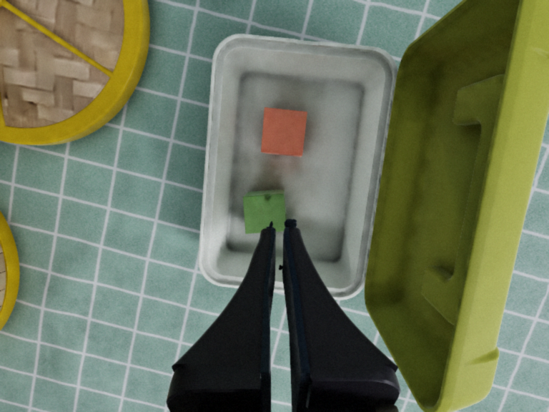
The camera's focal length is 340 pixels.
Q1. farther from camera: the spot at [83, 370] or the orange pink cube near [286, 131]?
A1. the spot at [83, 370]

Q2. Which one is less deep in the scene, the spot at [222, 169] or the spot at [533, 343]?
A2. the spot at [222, 169]

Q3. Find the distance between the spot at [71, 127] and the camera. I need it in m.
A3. 0.297 metres

